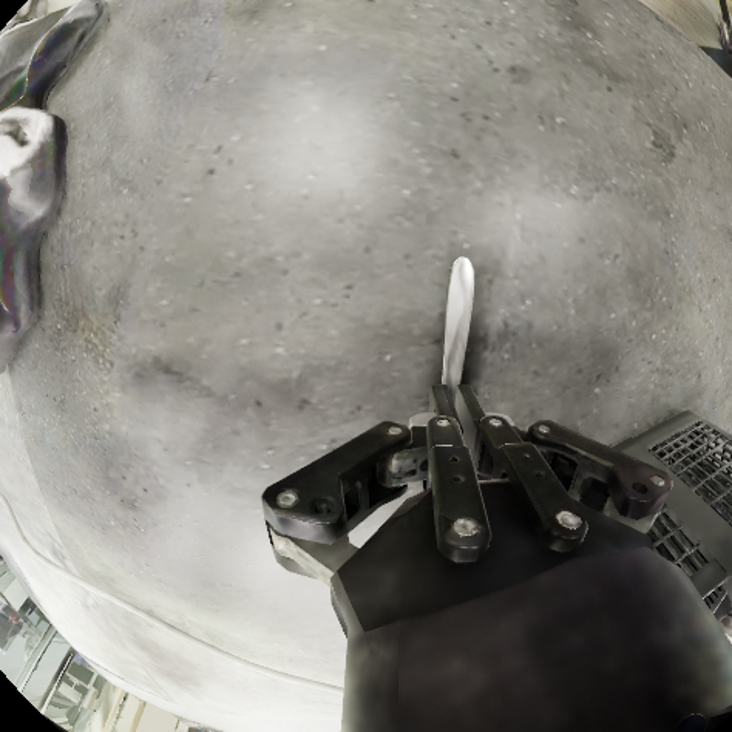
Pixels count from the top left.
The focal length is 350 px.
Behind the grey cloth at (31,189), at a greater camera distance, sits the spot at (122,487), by 88 mm.
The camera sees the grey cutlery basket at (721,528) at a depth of 84 mm.
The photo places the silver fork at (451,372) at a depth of 160 mm.
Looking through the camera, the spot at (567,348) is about 159 mm away.
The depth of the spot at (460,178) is 135 mm.
